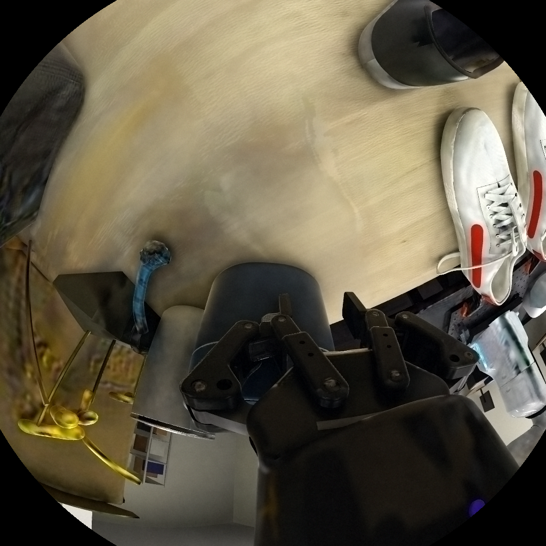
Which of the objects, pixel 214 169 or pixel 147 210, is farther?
pixel 147 210

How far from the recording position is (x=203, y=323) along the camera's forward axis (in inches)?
7.08

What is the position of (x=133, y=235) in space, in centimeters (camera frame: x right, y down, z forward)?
(-15.2, -4.0, 19.9)

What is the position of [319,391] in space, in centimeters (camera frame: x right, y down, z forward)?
(1.5, 3.9, 6.3)

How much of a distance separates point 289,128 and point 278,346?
154mm

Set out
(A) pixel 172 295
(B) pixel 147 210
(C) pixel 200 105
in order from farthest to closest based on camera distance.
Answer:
(A) pixel 172 295, (B) pixel 147 210, (C) pixel 200 105

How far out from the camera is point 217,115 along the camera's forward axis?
0.132m

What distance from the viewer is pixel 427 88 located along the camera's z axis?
102mm

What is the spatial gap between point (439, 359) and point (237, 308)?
0.478ft

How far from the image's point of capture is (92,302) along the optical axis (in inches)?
8.15

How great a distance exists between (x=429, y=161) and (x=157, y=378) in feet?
1.133

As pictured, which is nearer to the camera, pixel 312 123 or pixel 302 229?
pixel 312 123

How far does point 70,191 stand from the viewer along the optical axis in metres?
0.155

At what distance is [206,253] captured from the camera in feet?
0.710

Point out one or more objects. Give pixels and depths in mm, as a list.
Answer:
- blue curved rod [153, 255]: 191 mm
- clamp [475, 303]: 268 mm
- hollow metallic cylinder [203, 435]: 168 mm

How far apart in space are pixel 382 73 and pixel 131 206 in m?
0.243

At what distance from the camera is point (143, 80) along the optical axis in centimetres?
10.2

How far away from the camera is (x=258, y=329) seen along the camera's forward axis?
112mm
